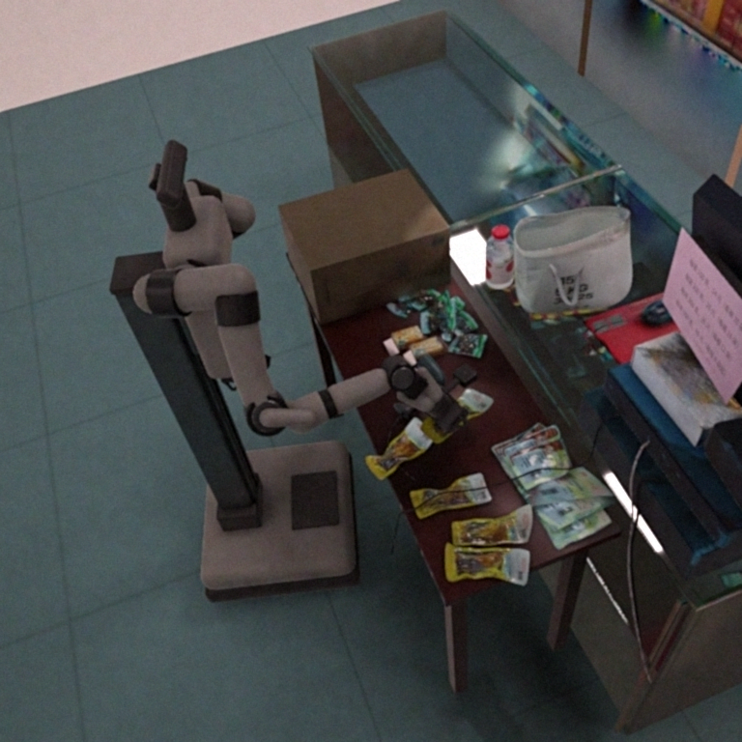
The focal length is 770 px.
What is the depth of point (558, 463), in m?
1.754
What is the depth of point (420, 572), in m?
2.467
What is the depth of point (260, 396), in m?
1.519
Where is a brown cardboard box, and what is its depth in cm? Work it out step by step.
Pixel: (330, 241)
Opposite edges: (292, 266), (445, 221)
Span in the image = √((445 − 292)² + (266 − 221)²) = 159 px
Physical span ≈ 45.7 cm
Distance from the camera = focal length × physical span / span in the image = 770 × 45.7 / 159 = 221.3 cm
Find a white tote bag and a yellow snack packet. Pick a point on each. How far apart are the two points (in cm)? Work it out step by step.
White tote bag: pixel (592, 238), depth ≈ 175.8 cm
Yellow snack packet: pixel (500, 527), depth ≈ 166.9 cm
Difference in the image plane ≈ 68.1 cm
Depth difference = 175.8 − 166.9 = 8.9 cm
Distance = √(difference in the image plane² + depth difference²) = √(68.1² + 8.9²) = 68.7 cm
